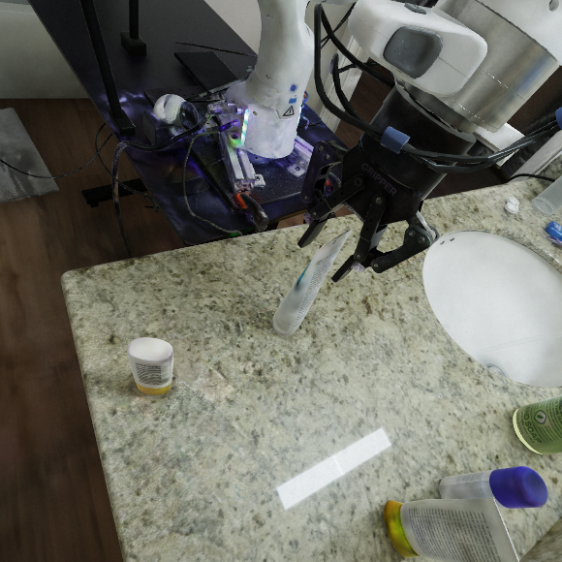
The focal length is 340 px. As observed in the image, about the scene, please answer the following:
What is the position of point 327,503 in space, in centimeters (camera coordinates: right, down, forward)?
(5.2, 25.3, 38.1)

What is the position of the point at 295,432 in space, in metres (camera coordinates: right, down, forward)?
(0.017, 0.187, 0.414)

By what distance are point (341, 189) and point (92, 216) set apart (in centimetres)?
151.7

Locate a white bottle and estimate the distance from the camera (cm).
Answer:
(144, 354), 30.3 cm

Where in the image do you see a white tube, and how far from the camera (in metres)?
(457, 521), 0.303 metres

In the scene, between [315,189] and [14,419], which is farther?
[14,419]

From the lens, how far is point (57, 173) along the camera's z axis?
159.3 centimetres

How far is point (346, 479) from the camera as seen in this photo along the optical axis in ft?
1.316

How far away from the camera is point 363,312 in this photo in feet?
1.798

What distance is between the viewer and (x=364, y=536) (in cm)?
37.3

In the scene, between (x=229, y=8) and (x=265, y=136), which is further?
(x=229, y=8)

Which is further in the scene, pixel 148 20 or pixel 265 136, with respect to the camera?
pixel 148 20

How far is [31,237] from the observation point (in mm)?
1377

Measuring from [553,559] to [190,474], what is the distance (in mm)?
416

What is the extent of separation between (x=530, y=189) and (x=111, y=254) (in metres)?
1.485

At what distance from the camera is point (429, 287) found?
2.574 ft

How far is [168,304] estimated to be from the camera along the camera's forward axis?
0.462 m

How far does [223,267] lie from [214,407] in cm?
20.8

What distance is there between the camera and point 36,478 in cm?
96.4
